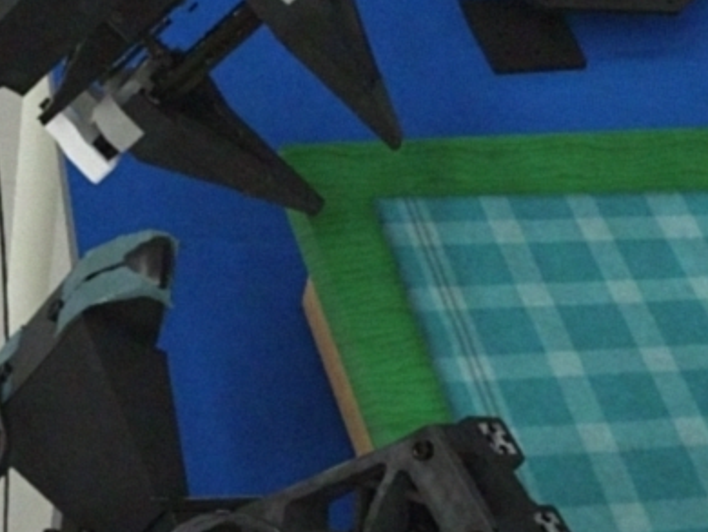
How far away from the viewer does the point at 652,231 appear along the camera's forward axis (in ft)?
2.66

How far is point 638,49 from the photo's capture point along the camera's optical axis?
107.6 cm

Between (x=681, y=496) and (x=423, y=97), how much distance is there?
36.9cm

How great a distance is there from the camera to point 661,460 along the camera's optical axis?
2.323ft

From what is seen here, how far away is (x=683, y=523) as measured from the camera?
686 millimetres

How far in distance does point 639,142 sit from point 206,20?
0.920 ft

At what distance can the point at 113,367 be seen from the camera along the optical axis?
1.604ft

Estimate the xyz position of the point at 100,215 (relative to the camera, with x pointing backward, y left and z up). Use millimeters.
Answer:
(-882, 126, 25)

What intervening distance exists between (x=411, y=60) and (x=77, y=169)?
0.22 metres

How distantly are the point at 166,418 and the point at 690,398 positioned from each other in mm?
310

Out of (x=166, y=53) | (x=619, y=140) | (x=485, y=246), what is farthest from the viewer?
(x=619, y=140)

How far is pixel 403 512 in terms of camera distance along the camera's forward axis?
48.0cm

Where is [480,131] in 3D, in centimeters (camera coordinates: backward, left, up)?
(-98.9, -7.0, 7.5)

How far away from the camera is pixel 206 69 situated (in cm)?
69.2

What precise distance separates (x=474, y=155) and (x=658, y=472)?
19.7 centimetres

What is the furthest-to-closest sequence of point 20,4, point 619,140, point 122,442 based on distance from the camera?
point 619,140 > point 20,4 > point 122,442

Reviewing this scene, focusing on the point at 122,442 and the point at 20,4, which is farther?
the point at 20,4

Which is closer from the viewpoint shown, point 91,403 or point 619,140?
point 91,403

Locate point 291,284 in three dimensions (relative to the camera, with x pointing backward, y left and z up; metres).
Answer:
(-0.872, 0.031, -0.009)

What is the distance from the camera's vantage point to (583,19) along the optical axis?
3.561ft

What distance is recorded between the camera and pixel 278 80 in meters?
0.99

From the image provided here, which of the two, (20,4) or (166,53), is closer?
(20,4)

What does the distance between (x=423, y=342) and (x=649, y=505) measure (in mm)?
115
